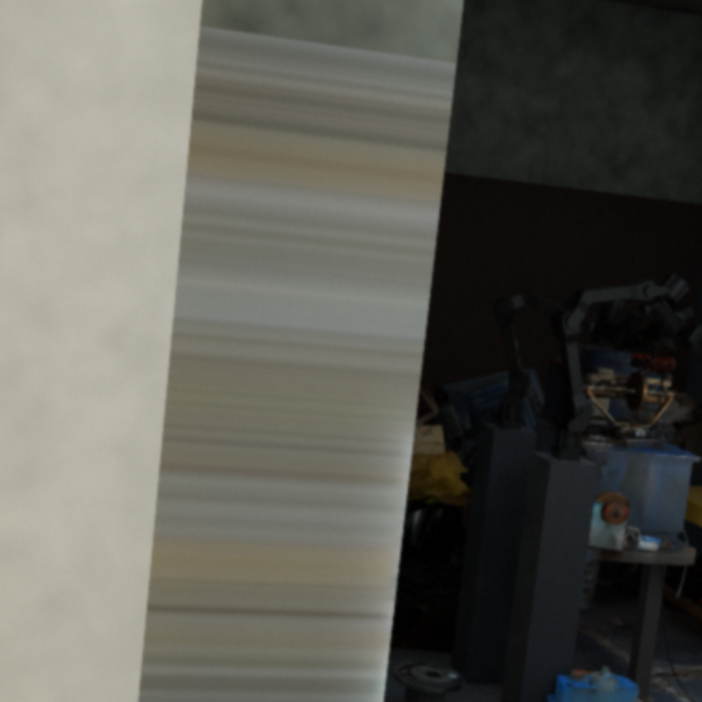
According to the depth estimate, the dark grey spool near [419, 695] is 3.05 m from the camera.
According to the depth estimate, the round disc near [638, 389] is 3.45 m from the camera.
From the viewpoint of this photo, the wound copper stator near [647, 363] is 3.24 m away.
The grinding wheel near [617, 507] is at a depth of 3.13 m.
